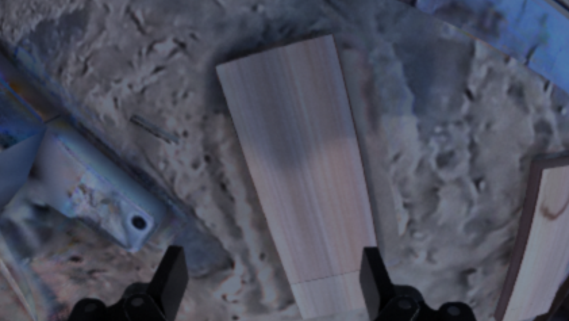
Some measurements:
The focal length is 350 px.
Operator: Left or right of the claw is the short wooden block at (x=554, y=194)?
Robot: right
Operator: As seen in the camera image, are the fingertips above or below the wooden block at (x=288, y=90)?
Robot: below
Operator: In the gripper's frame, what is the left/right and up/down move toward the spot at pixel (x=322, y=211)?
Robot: 32 mm right, then 17 mm down
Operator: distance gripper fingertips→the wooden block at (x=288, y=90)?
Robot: 97 mm
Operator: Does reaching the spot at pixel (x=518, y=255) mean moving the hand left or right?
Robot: right
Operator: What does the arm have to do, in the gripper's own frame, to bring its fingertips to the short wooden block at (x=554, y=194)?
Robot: 247 mm right, then 12 mm down, then 76 mm forward
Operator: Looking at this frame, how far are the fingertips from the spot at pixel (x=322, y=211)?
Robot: 78 mm
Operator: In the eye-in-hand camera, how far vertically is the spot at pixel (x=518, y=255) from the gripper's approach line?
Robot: 83 mm down
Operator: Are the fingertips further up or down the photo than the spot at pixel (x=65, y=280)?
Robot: up
